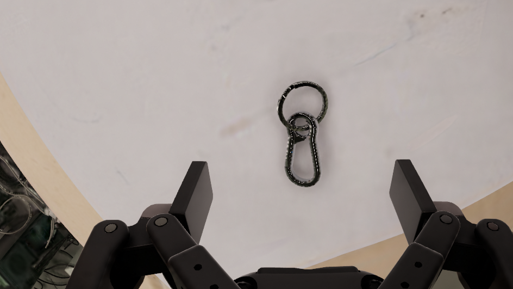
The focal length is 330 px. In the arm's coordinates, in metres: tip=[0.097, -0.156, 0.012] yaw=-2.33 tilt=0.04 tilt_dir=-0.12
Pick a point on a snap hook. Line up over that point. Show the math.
Snap hook: at (313, 142)
Spot straight below the gripper: (300, 139)
Error right in the picture: about 0.008 m
Error up in the picture: about 0.001 m
Picture right, in the arm's axes = (cos(yaw), sin(yaw)) = (cos(-2.33), sin(-2.33)) = (-0.688, -0.725)
Picture up, in the arm's axes = (-sin(yaw), cos(yaw)) = (0.725, -0.688)
Move = error right * picture right + error up * picture up = 0.008 * (-0.688, -0.725) + 0.001 * (0.725, -0.688) = (-0.005, -0.006) m
New position = tip + move = (0.097, -0.156) + (-0.005, -0.006) = (0.092, -0.162) m
Distance to move = sqrt((-0.005)^2 + (-0.006)^2) = 0.008 m
Lined up to begin with (within 0.02 m)? 0.008 < 0.02, so yes
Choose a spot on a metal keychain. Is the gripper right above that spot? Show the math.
Metal keychain: at (321, 91)
Spot straight below the gripper: (300, 139)
Error right in the picture: about 0.011 m
Error up in the picture: about 0.027 m
Picture right, in the arm's axes = (cos(yaw), sin(yaw)) = (cos(-2.33), sin(-2.33)) = (-0.688, -0.725)
Picture up, in the arm's axes = (-sin(yaw), cos(yaw)) = (0.725, -0.688)
Move = error right * picture right + error up * picture up = 0.011 * (-0.688, -0.725) + 0.027 * (0.725, -0.688) = (0.012, -0.027) m
New position = tip + move = (0.097, -0.156) + (0.012, -0.027) = (0.109, -0.183) m
Distance to move = sqrt(0.012^2 + (-0.027)^2) = 0.030 m
Lined up (within 0.02 m)? 0.030 >= 0.02, so no
